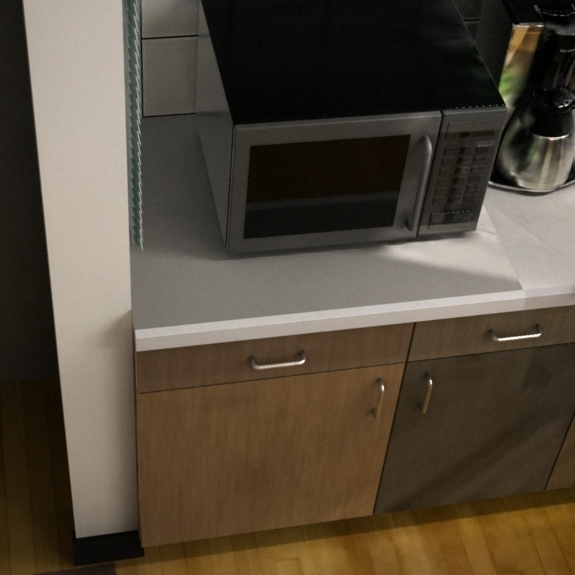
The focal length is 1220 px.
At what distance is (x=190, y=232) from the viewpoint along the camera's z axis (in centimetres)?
239.4

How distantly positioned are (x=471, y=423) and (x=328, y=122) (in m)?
0.852

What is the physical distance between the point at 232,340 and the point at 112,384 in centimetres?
29.4

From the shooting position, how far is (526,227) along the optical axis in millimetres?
2474

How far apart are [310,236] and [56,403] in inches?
43.30

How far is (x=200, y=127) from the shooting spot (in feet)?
8.341

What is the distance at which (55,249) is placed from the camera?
2.096 metres

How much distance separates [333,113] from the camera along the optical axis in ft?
7.076

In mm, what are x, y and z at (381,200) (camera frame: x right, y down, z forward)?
(178, -164, 2300)

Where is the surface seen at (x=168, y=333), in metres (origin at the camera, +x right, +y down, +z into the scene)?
(-0.217, 0.083, 2.207)

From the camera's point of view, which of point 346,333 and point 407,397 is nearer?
point 346,333

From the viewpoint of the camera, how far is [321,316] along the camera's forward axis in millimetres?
2263

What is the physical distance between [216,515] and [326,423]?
369mm

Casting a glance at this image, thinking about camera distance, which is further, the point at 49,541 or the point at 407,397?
the point at 49,541

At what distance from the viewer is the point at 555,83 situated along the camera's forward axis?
7.872 ft

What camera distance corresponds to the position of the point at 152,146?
2565 mm

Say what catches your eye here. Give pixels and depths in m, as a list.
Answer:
- steel coffee carafe [550, 143]: 2.455 m
- low door [260, 457]: 2.588 m

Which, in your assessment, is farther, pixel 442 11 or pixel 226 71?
pixel 442 11
